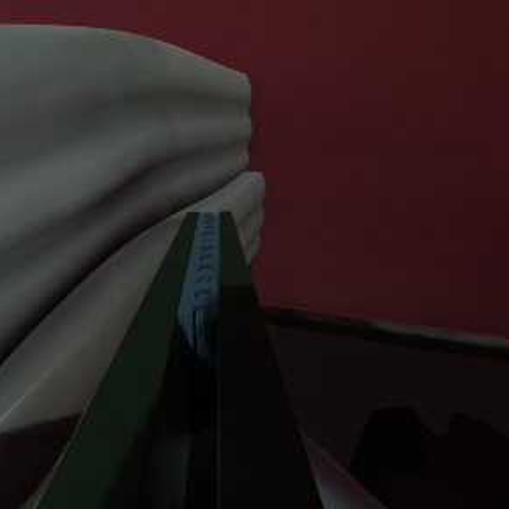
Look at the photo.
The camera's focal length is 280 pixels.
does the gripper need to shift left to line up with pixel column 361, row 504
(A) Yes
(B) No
B
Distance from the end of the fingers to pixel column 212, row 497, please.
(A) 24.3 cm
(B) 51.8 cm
A
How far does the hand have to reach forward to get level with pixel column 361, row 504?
1.8 cm
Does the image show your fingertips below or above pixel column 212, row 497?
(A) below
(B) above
B
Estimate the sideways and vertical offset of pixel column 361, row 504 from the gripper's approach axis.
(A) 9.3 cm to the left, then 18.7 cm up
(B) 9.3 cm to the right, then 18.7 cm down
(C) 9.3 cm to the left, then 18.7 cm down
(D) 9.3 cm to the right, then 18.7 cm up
B
